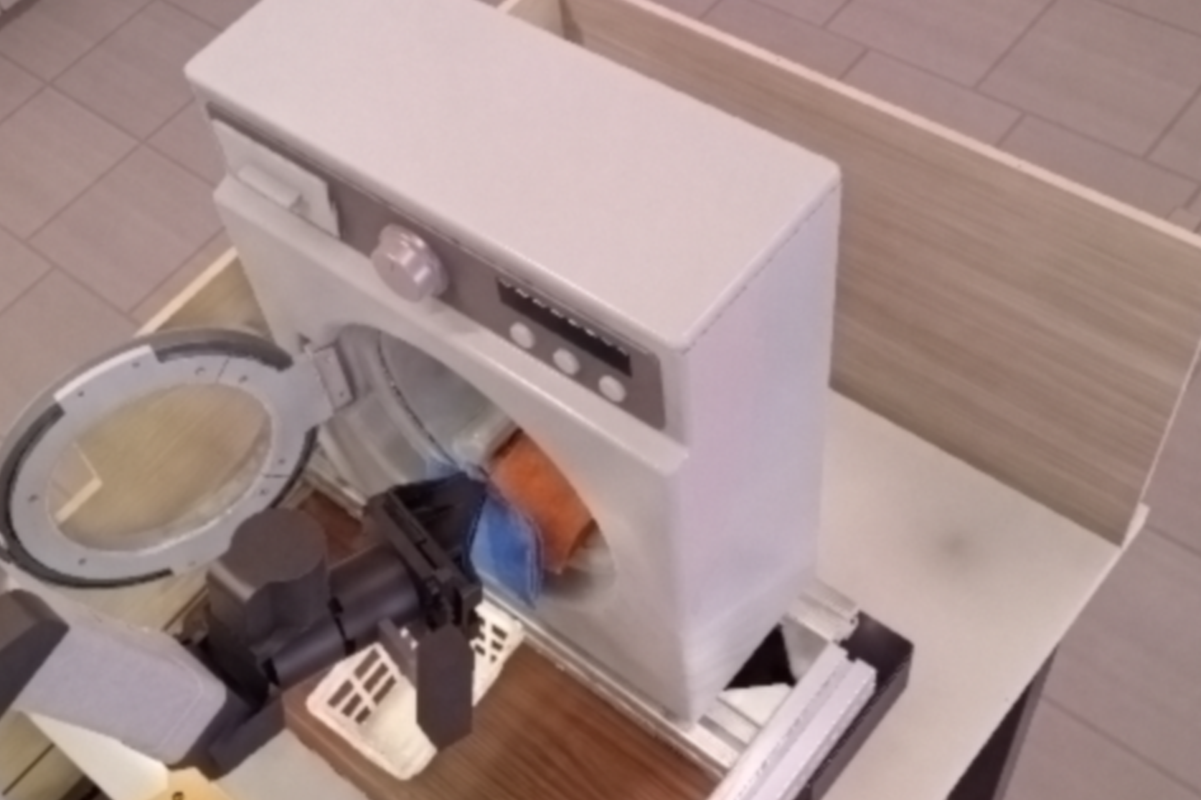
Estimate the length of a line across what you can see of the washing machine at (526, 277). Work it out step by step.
Real size ~ 48.1 cm
Edge pixels: (203, 48), (822, 487)
Apparent size = sqrt((822 - 203)**2 + (487 - 48)**2) = 759 px
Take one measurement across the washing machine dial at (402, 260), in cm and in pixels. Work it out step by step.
Real size ~ 4.8 cm
Edge pixels: (378, 236), (436, 294)
Apparent size = sqrt((436 - 378)**2 + (294 - 236)**2) = 82 px
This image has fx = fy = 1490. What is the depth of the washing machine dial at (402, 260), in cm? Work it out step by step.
Distance from the camera = focal length * real size / apparent size = 1490 * 4.8 / 82 = 87.2 cm
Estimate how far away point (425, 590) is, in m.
0.934
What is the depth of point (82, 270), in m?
2.718
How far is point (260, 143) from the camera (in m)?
0.902
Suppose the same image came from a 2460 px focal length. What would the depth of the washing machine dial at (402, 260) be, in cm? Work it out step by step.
Distance from the camera = focal length * real size / apparent size = 2460 * 4.8 / 82 = 144.0 cm
